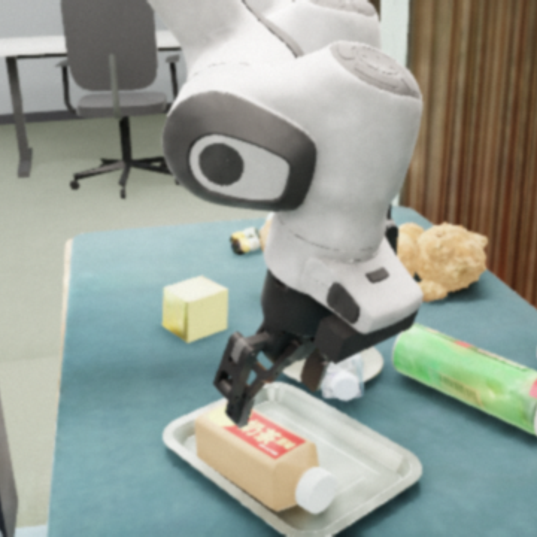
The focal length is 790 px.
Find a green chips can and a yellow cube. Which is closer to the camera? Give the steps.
Green chips can: at (501, 390), depth ≈ 85.9 cm
Yellow cube: at (200, 308), depth ≈ 108.5 cm
Depths: 85.9 < 108.5
Closer: green chips can
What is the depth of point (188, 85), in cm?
56.7
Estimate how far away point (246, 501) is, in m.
0.746
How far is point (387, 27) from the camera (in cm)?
156.2
